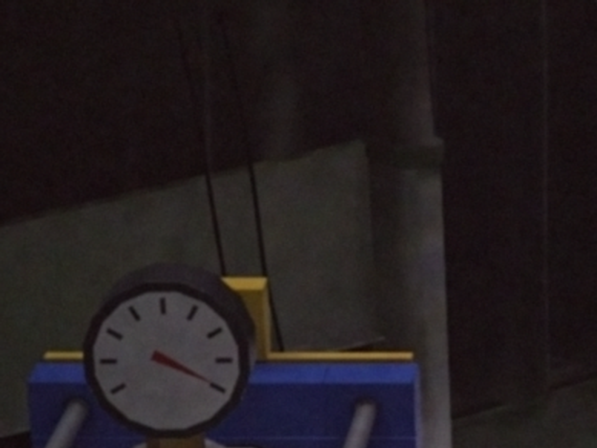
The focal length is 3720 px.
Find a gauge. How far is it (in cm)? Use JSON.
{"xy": [189, 347], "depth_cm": 97.5}
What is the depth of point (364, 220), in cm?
261.6
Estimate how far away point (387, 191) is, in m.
2.591
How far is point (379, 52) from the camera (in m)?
2.558
